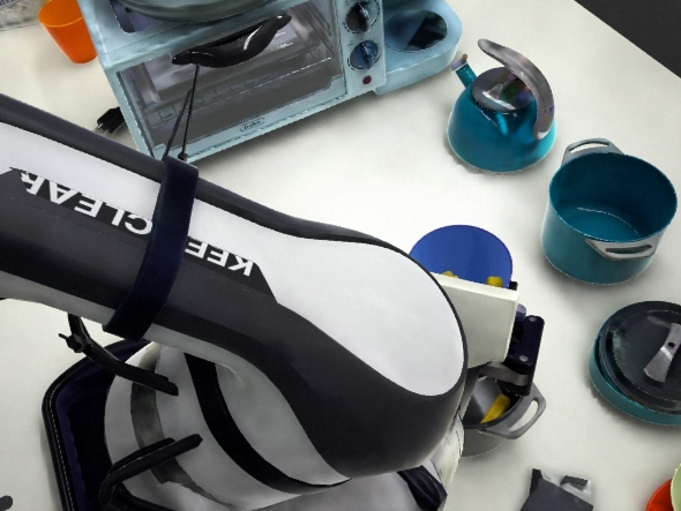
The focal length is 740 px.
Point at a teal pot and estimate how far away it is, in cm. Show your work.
Position in the image: (607, 216)
Endpoints: (572, 277), (633, 155)
Size in pixels = √((633 − 572)² + (277 − 155)²) = 136 px
True size ≈ 13.4 cm
Depth = focal length × true size / size in pixels = 740 × 13.4 / 136 = 72.9 cm
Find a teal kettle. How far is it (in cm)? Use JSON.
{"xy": [530, 132], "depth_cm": 81.3}
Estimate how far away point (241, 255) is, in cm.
25.6
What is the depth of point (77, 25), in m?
1.049
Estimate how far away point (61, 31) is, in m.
1.048
